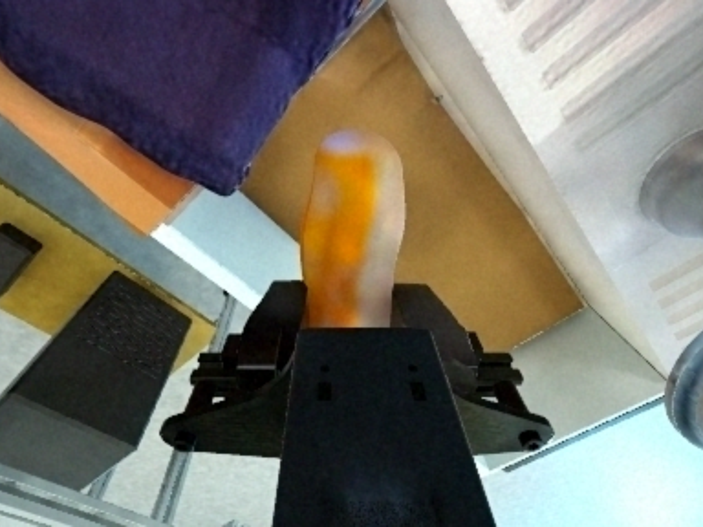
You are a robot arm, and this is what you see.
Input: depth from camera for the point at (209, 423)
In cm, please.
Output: approx. 9.1 centimeters
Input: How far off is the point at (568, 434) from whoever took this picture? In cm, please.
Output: approx. 30.7 centimeters
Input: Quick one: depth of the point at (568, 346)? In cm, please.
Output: approx. 35.3 centimeters
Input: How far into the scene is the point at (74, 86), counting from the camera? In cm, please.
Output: approx. 13.5 centimeters
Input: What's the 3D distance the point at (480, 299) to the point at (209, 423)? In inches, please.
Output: approx. 11.8 inches
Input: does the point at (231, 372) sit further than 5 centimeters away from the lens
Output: yes
